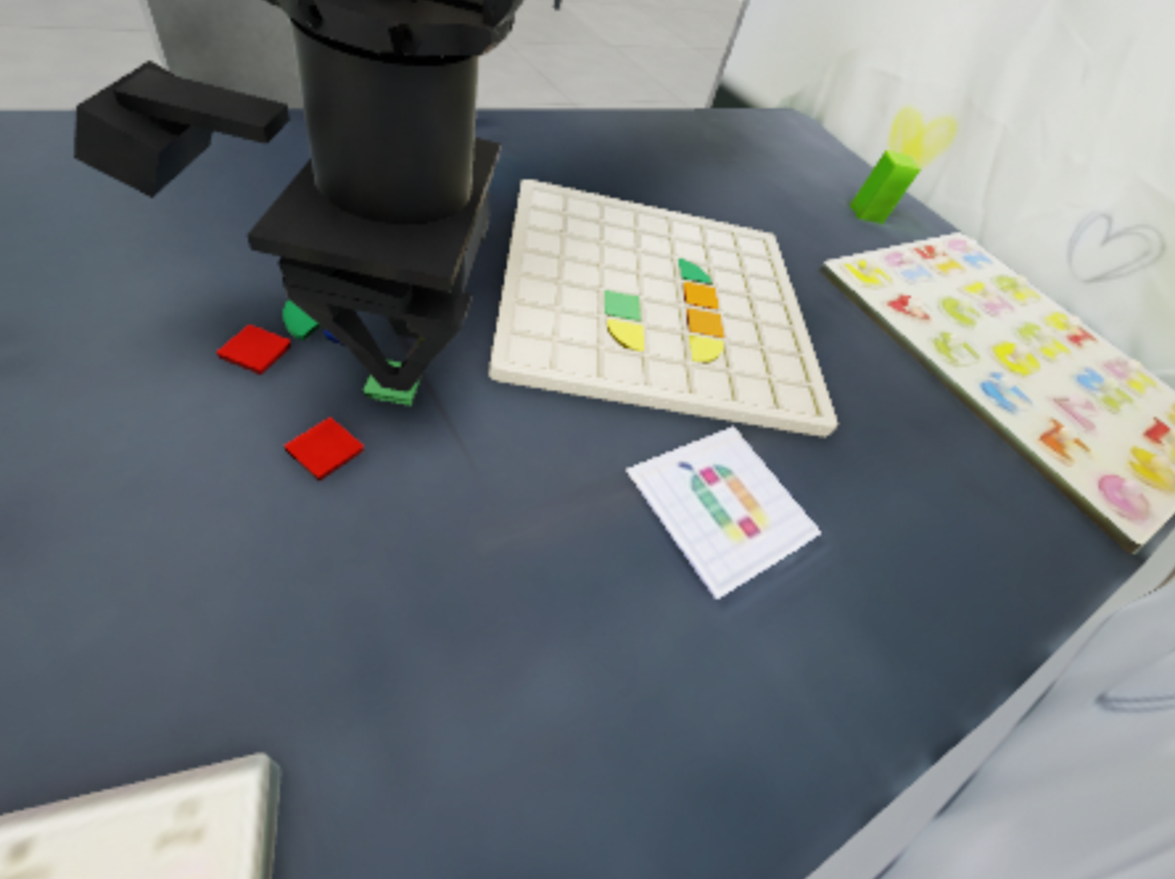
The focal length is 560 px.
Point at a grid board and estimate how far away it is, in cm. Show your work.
Location: (553, 220)
Edges: (504, 279), (807, 330)
Apparent size = sqrt((807 - 504)**2 + (330 - 279)**2) = 307 px
Real size ~ 21.9 cm
Depth = focal length * real size / apparent size = 560 * 21.9 / 307 = 39.9 cm
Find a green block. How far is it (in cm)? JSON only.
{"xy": [877, 194], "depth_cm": 55.2}
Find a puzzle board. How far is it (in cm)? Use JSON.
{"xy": [1118, 447], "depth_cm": 41.1}
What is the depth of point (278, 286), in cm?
33.3
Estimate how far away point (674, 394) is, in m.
0.34
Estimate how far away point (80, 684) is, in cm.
19.5
